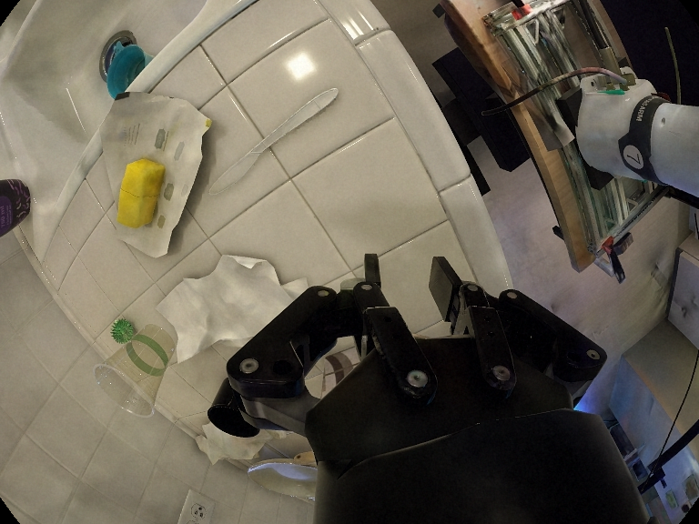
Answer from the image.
- How far away does the yellow butter @ (143, 178) sit from the point where this was shot?
- 22.2 centimetres
- What distance separates pixel (557, 495) from the camera?
- 2.3 centimetres
- How far is pixel (460, 173) away from the plastic knife @ (322, 102)?
- 14.0 centimetres
- What is the direct line distance between the yellow butter @ (143, 178) and pixel (557, 495)?
- 32.1 centimetres
- Does the wax paper @ (171, 139) sit beyond the 48 centimetres mark from the camera? (yes/no)
- no
- Give me the depth of the clear cup @ (141, 376).
- 25.9 centimetres
- What's the length of the vector from the wax paper @ (171, 139) to pixel (126, 289)?
- 22.0 centimetres
- Say which is more distant from the camera: pixel (292, 228) or the plastic knife @ (322, 102).
- pixel (292, 228)
